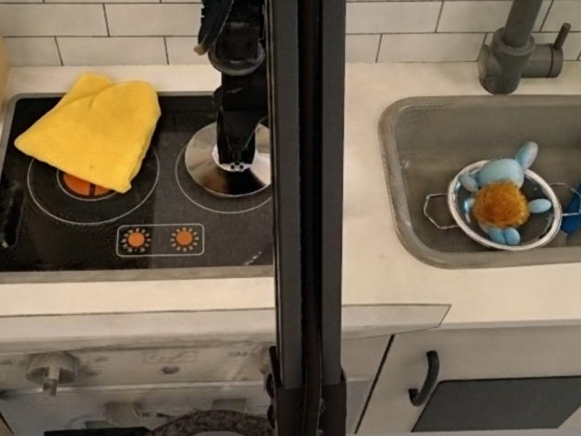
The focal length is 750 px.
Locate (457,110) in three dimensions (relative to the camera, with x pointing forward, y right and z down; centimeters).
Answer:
(69.1, 15.4, -9.9)

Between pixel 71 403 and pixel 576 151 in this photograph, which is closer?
pixel 71 403

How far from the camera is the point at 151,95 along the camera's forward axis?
641 mm

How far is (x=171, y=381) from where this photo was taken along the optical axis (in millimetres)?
644

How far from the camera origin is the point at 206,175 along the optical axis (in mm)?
606

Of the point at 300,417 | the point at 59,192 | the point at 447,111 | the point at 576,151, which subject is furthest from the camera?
the point at 576,151

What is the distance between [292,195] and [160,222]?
1.277 feet

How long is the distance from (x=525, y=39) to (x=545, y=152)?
0.448ft

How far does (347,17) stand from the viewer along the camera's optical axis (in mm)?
669

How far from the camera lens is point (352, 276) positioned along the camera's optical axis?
58.2cm

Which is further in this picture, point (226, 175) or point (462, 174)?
point (462, 174)

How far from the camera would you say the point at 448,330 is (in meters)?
0.590

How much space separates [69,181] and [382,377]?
32.0 centimetres

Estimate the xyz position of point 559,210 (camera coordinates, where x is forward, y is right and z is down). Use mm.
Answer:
(673, 241, -7)

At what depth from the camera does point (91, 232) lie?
587 millimetres

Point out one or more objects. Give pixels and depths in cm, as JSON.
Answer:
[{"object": "yellow cloth", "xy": [108, 131], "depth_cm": 62.5}, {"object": "plush toy", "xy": [492, 174], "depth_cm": 66.5}, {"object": "tap lever", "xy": [566, 27], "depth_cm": 65.4}, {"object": "stove knob", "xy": [51, 364], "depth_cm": 57.0}]

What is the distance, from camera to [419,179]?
28.51 inches

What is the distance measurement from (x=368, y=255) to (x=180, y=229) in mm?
151
